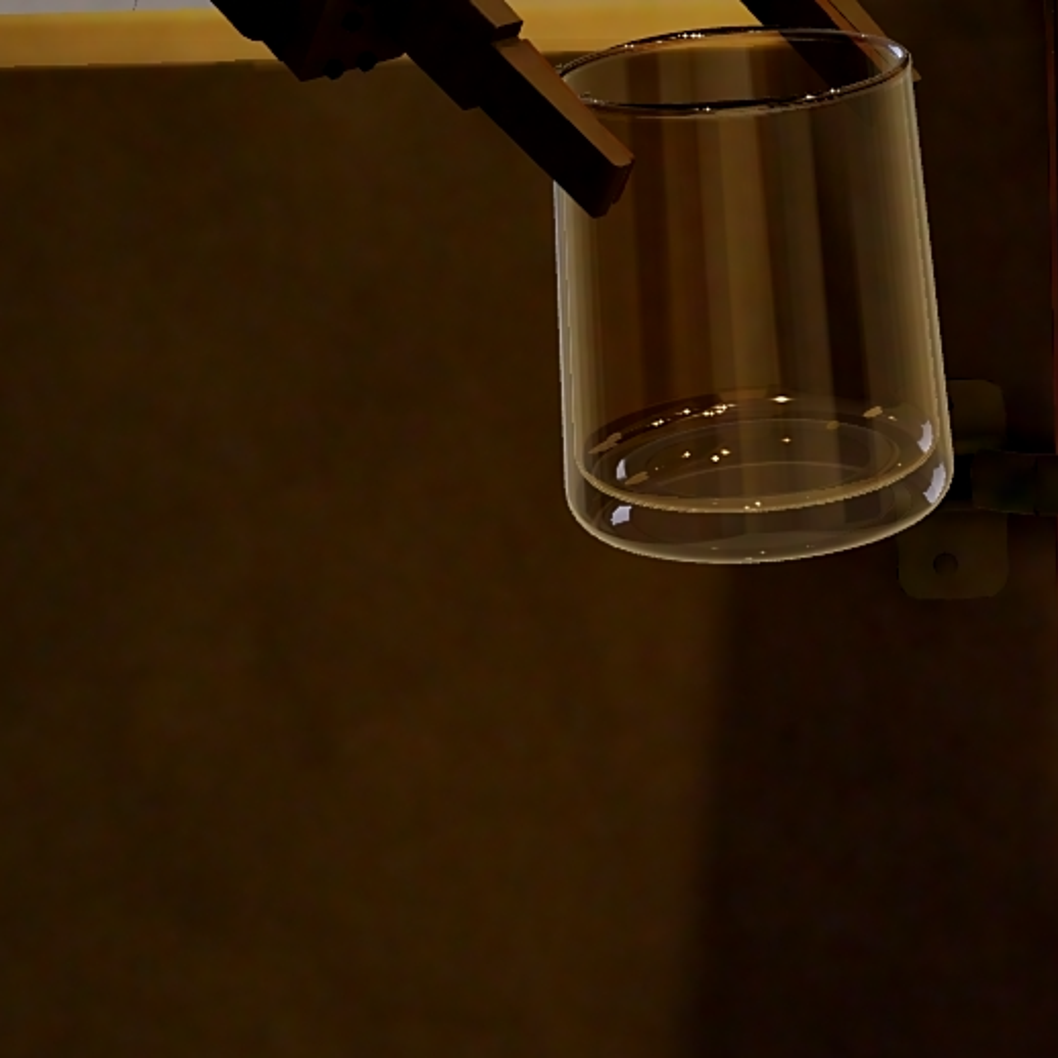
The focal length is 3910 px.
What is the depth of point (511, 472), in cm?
103.9
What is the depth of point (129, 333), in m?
1.028
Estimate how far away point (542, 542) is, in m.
1.046
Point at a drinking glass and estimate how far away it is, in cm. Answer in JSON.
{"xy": [679, 329], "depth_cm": 73.9}
